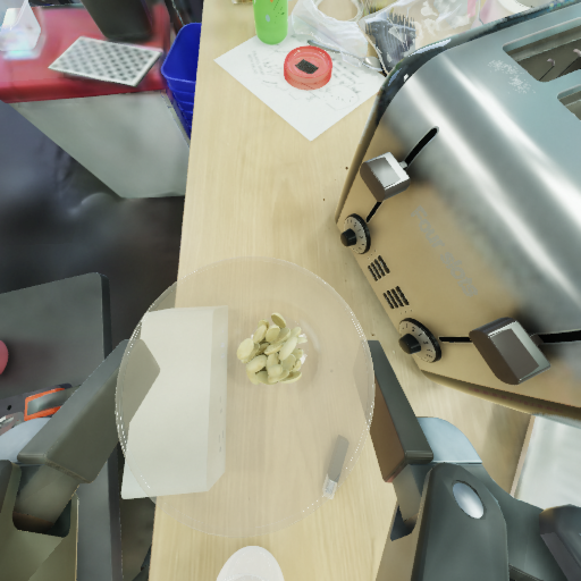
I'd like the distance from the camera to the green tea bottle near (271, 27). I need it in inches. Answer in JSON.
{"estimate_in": 14.7}
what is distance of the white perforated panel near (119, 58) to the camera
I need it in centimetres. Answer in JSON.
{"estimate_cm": 61.7}
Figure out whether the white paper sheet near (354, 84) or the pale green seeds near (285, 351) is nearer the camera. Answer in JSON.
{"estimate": "pale green seeds"}
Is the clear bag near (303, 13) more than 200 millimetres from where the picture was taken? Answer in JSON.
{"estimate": true}
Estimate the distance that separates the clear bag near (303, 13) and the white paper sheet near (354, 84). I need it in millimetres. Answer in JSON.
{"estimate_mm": 207}
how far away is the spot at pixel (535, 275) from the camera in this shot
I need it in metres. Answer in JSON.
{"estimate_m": 0.106}
